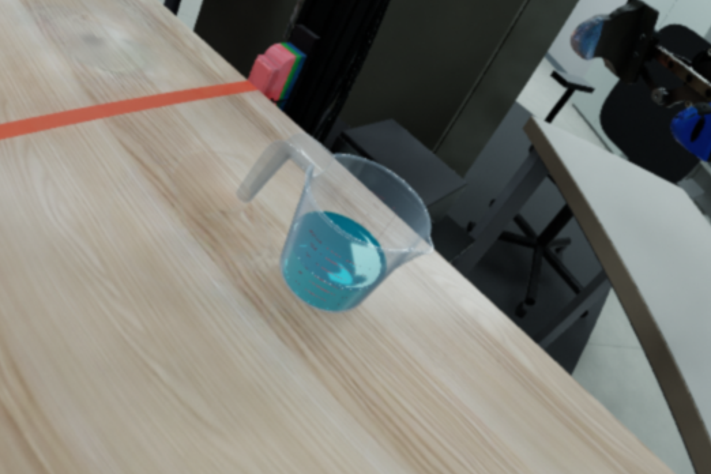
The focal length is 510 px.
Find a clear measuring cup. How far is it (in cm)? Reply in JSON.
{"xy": [349, 206], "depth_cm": 40.0}
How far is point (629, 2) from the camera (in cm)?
31.4
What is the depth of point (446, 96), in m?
1.081
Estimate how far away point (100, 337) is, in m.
0.277
